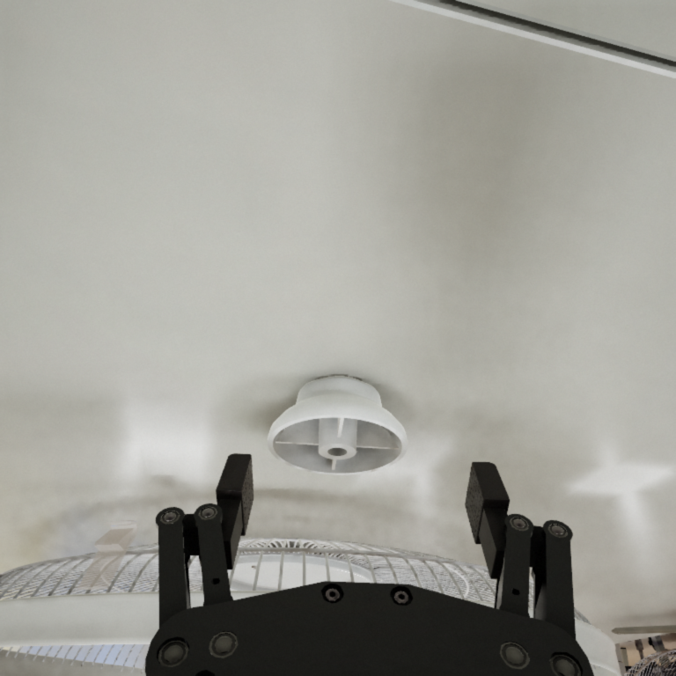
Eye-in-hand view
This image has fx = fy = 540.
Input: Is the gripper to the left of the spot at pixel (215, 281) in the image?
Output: No.
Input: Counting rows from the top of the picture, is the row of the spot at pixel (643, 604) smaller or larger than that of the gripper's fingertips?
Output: Larger.
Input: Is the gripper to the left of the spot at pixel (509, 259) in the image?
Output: Yes.
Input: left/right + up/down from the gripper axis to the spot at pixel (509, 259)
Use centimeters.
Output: 4.0 cm right, 7.3 cm up.
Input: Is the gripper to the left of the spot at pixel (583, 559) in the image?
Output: Yes.
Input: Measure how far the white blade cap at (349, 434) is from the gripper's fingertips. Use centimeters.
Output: 2.3 cm.
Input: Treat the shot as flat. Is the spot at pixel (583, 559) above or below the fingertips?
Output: Below.
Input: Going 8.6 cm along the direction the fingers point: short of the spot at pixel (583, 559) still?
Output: Yes.
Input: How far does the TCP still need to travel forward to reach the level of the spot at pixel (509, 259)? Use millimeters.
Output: 8 mm.
